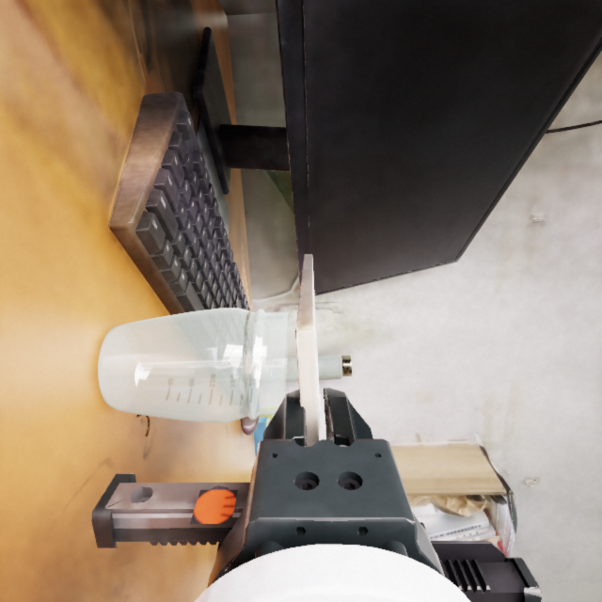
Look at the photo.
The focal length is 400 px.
Query: Tell me if pixel (314, 177) is nearer to the camera than 760 millimeters. Answer in JSON.
Result: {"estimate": true}
Query: Find the distance between the black keyboard near (164, 191) and the camera. In mm, please. Answer in JSON.
Result: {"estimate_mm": 277}
Query: Tell which is farther away: pixel (484, 131) or the clear container near (175, 349). Answer in JSON.
Result: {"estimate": "pixel (484, 131)"}
Query: Give me the depth of pixel (382, 13). In mm, please. Answer in JSON.
Result: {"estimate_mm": 306}
